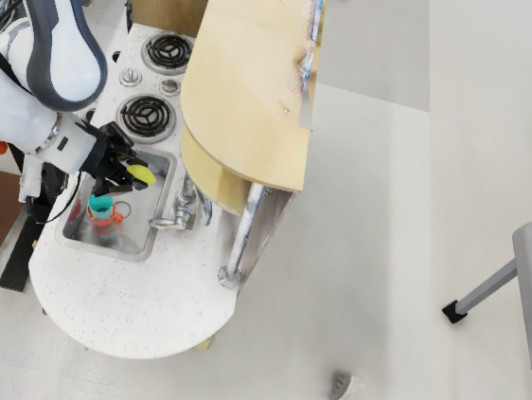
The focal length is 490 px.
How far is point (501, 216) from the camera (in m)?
1.777
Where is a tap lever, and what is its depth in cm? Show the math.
Location: (155, 224)
Edges: (149, 220), (187, 220)
Size in pixels = 187 - 149 = 38 px
Physical size ≈ 7.5 cm
Distance = focal length * physical size / size in pixels = 490 * 7.5 / 38 = 96.7 cm
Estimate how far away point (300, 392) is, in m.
1.373
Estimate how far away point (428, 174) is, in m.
1.828
